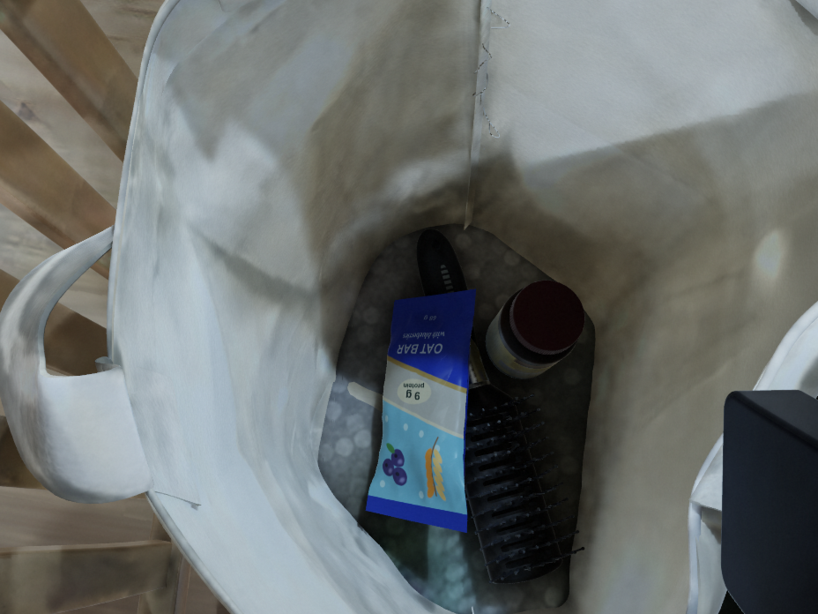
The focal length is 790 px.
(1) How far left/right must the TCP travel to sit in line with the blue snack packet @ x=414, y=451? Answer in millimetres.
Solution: right 34
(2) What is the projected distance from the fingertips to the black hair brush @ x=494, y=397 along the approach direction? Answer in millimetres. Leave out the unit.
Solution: 395
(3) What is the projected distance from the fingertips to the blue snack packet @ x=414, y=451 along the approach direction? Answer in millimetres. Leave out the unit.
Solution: 364
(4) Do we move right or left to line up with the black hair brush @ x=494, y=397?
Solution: right
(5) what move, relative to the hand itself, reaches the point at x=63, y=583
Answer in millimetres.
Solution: left 115, then down 136, then forward 209
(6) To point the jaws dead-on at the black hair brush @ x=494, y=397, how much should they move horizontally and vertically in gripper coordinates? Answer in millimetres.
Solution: right 85, then down 120
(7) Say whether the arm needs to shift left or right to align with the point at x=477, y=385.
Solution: right
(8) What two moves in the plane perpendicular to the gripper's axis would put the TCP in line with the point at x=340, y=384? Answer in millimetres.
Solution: left 12, then down 122
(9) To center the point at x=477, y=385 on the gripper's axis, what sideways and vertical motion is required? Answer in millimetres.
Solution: right 75, then down 114
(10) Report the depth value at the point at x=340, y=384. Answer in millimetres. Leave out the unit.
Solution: 532
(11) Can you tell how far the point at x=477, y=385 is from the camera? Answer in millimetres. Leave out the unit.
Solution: 500
